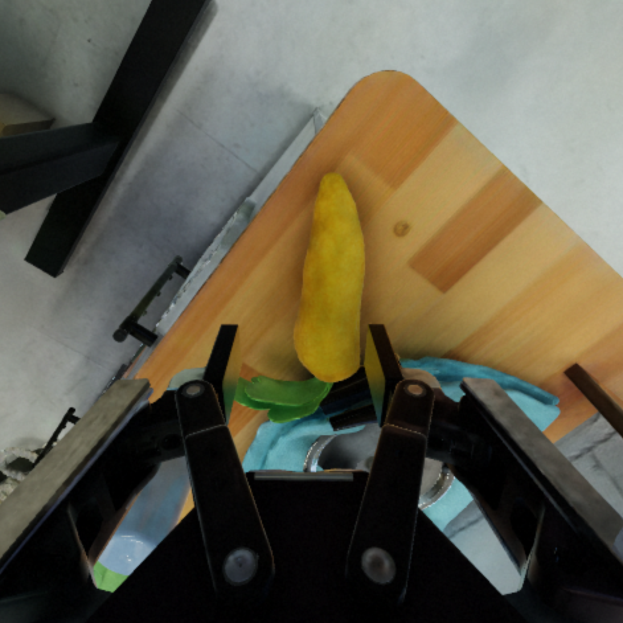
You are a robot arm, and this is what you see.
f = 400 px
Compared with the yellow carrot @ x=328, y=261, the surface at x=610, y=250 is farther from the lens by 0.64 meters.
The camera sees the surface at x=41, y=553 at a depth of 0.08 meters.
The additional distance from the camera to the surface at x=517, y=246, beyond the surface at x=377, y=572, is 0.13 meters.
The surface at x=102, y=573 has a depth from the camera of 0.47 meters.
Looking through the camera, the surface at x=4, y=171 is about 0.41 meters away.
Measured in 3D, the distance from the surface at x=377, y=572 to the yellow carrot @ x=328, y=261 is 0.12 meters.
